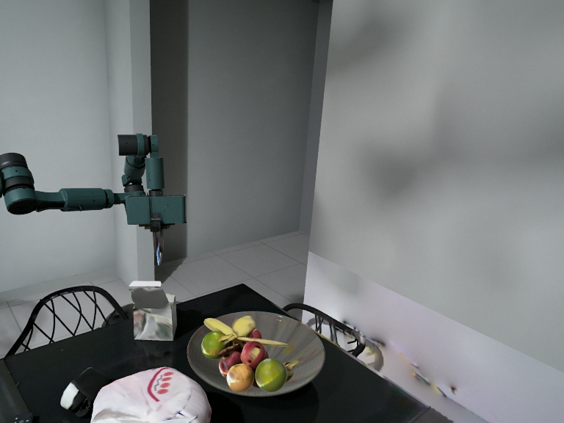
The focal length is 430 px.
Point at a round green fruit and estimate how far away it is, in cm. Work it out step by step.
Pixel: (267, 375)
Edges: (255, 374), (287, 374)
Span in pixels = 287 − 255 = 32 px
Physical span ≈ 7.6 cm
Depth = focal length × physical span / span in pixels = 430 × 7.6 / 32 = 102.1 cm
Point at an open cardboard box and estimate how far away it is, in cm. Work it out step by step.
Pixel: (158, 307)
Edges: (133, 314), (176, 313)
Span in pixels = √((176 − 133)² + (314 − 313)²) = 43 px
Physical span ≈ 12.1 cm
Depth = focal length × physical span / span in pixels = 430 × 12.1 / 43 = 121.0 cm
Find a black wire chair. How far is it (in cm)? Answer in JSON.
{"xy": [32, 321], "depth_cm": 139.5}
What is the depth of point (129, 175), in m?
1.248
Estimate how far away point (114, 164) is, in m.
2.928
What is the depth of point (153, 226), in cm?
110.3
